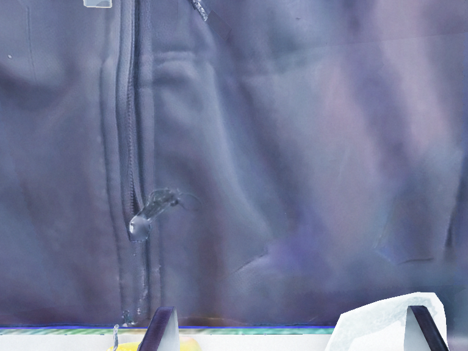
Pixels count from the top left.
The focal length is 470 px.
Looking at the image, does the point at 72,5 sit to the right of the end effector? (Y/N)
N
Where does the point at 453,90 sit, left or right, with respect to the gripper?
right
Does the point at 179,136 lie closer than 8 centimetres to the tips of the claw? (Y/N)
N
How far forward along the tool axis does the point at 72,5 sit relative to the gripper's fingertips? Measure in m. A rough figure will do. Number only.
0.06
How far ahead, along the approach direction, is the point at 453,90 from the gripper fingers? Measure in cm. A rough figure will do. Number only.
5
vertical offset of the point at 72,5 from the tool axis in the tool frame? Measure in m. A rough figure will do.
up: 0.12
